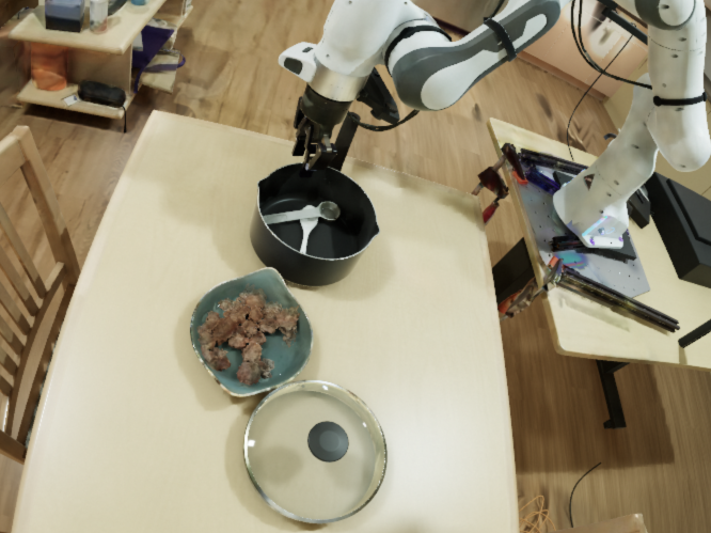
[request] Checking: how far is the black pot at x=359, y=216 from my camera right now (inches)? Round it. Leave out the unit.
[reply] 34
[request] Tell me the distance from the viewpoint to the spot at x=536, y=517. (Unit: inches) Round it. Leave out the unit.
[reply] 60
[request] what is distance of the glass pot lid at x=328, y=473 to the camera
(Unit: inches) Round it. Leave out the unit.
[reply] 23
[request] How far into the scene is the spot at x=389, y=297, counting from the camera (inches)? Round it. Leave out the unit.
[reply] 33
